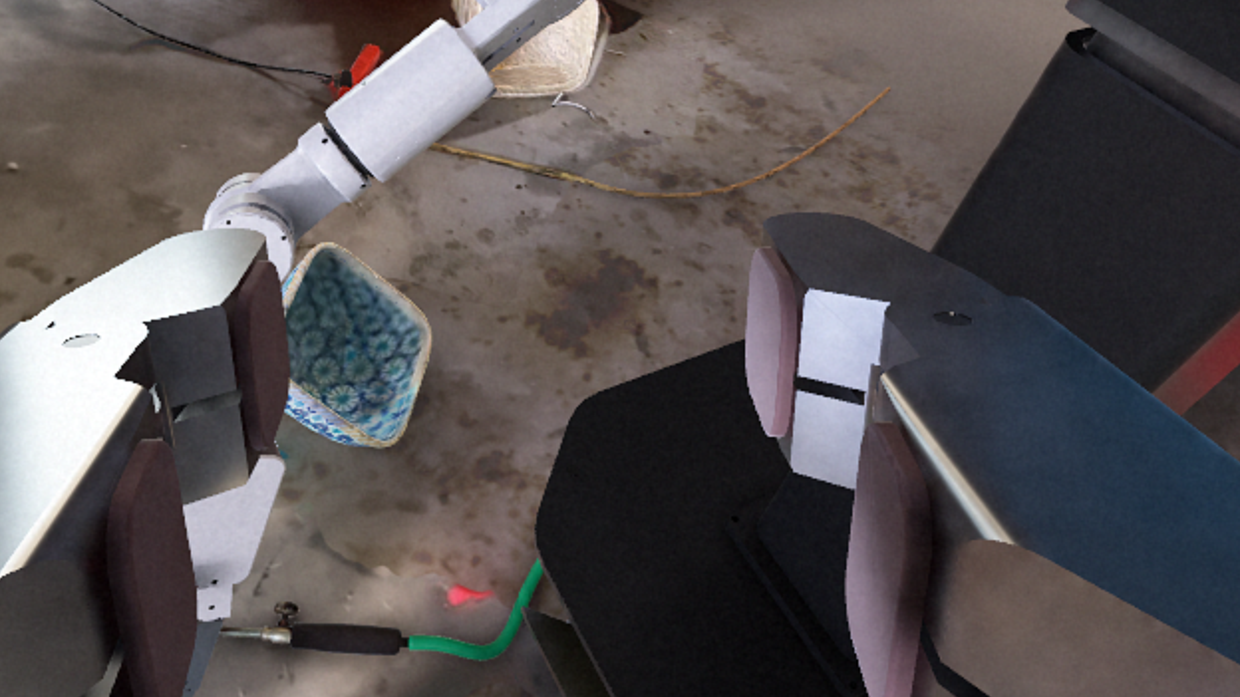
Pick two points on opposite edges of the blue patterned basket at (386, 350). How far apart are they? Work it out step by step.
Actual size: about 24.0 cm
Opposite edges: (356, 258), (356, 446)
Size in pixels = 446 - 258 = 188 px
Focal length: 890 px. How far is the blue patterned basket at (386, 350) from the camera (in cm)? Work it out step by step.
Distance from the camera = focal length * actual size / size in pixels = 890 * 24.0 / 188 = 113.6 cm
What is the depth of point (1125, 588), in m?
0.070
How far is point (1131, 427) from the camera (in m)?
0.093
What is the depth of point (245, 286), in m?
0.152
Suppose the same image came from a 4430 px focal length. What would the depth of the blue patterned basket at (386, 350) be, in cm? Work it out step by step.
Distance from the camera = focal length * actual size / size in pixels = 4430 * 24.0 / 188 = 565.5 cm
